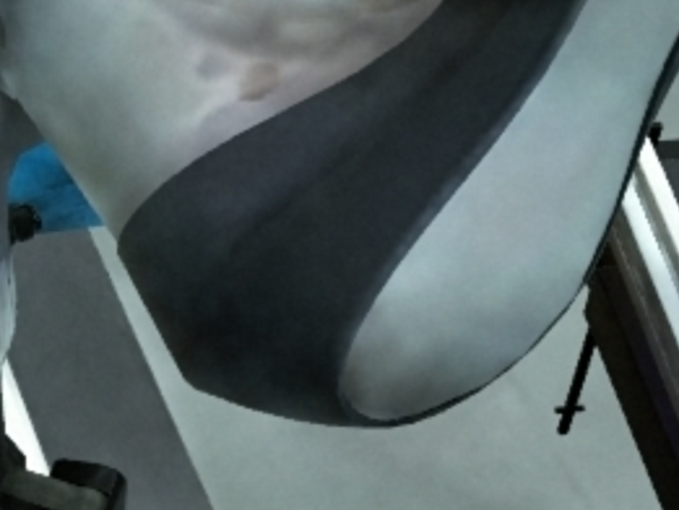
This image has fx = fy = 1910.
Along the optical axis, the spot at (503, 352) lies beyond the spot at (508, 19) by 53 mm.
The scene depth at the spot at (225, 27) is 350 mm.
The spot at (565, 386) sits 2007 mm from the camera.
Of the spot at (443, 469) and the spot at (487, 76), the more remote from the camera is the spot at (443, 469).
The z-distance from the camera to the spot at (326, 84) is 339 mm.
